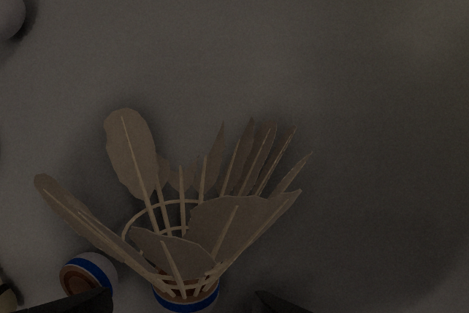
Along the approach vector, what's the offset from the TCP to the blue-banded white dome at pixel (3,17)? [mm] The blue-banded white dome at pixel (3,17): 13 mm.
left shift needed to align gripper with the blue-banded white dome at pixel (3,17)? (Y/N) Y
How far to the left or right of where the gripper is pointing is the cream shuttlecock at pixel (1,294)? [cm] For the cream shuttlecock at pixel (1,294): 13.7 cm left.
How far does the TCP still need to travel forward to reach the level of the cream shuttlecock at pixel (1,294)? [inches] Around 1.6 in to go.
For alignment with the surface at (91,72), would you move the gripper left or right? left
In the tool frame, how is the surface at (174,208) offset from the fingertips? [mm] Using the gripper's own axes, the move from the fingertips to the surface at (174,208) is 3 mm left, 28 mm up and 23 mm forward.
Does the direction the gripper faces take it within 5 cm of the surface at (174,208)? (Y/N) Y
